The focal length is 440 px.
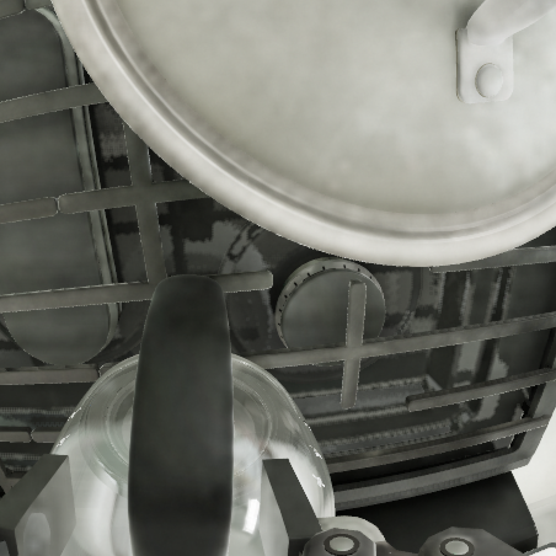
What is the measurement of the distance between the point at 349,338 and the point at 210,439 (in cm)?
15.2

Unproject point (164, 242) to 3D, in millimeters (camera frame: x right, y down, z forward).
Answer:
(-72, -23, 276)

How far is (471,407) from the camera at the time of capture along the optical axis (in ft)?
1.13

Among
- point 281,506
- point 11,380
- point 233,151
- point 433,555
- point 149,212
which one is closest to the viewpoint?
point 433,555

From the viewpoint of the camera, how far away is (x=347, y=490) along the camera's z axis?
318 millimetres

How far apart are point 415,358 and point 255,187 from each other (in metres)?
0.28

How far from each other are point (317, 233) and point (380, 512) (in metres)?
0.32

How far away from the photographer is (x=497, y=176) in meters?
0.12

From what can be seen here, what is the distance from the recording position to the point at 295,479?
92mm

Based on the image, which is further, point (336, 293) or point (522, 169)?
point (336, 293)

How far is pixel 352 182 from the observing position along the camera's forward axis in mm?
114

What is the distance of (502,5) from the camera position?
0.07 meters

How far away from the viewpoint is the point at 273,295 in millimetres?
298

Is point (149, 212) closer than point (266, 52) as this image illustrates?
No

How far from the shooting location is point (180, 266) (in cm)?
28.4

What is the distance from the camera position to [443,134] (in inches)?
4.16

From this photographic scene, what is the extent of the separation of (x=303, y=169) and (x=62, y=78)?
6.46 inches

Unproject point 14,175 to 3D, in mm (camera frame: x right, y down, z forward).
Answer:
(-145, -59, 211)

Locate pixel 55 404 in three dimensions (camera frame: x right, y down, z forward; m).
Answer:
(-0.177, 0.103, 0.315)

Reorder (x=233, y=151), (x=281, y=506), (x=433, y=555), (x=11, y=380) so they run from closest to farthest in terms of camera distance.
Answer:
1. (x=433, y=555)
2. (x=281, y=506)
3. (x=233, y=151)
4. (x=11, y=380)

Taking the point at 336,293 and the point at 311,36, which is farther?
the point at 336,293

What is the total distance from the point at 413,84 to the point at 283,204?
44mm

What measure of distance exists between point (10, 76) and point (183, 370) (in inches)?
7.47
